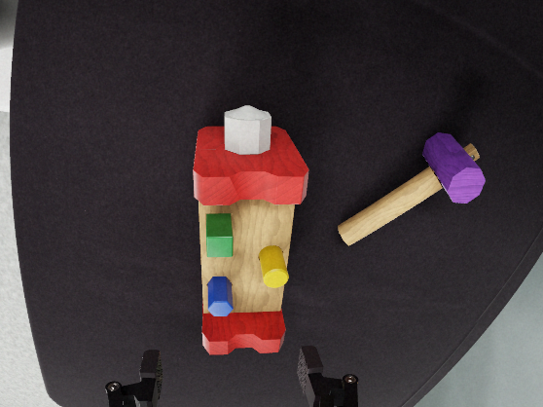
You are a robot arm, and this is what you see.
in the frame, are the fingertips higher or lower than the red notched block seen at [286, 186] lower
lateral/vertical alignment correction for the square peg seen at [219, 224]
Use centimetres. left 0.4cm; up 5.7cm
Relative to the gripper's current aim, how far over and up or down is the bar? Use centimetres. right 0.8cm; up 11.2cm
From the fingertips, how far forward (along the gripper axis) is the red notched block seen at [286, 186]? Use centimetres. approximately 3.1cm
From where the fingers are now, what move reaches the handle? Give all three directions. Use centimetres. right 13.4cm; up 6.3cm; forward 9.7cm
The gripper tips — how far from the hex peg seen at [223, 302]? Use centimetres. approximately 5.6cm
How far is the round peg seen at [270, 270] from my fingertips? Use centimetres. approximately 6.4cm
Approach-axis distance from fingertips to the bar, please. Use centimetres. approximately 5.4cm
